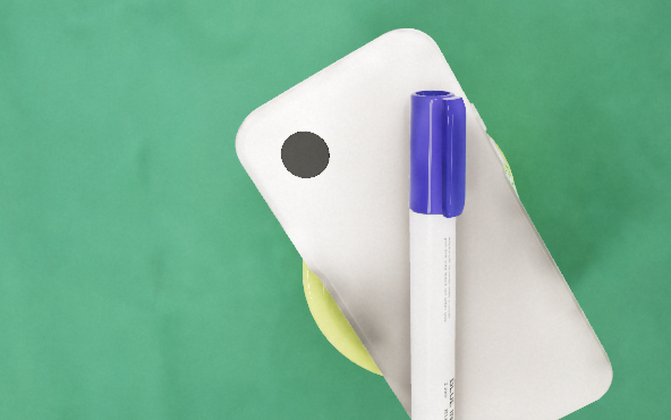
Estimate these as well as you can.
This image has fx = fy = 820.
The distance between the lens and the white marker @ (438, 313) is 26.3 cm.
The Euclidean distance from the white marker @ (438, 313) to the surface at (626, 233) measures 15.1 cm.
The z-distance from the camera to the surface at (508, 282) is 27.4 cm.
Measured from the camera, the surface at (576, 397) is 28.4 cm away.
